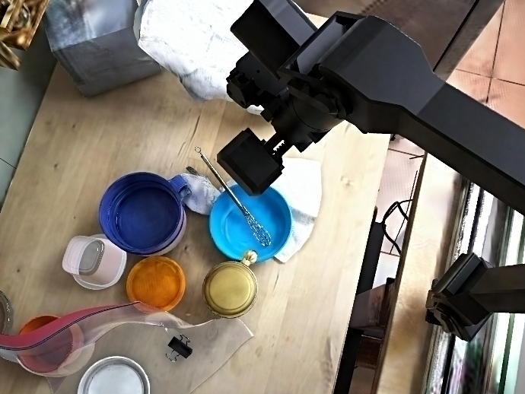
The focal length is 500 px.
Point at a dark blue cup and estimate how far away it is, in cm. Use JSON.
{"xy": [148, 211], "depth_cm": 71.0}
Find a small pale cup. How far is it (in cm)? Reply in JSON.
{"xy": [103, 268], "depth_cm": 66.2}
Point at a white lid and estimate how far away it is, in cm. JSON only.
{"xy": [119, 383], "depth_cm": 67.7}
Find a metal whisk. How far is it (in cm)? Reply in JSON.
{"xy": [226, 187], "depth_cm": 70.4}
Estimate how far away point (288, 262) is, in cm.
73.6
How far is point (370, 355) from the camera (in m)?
1.510
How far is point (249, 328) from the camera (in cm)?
71.4
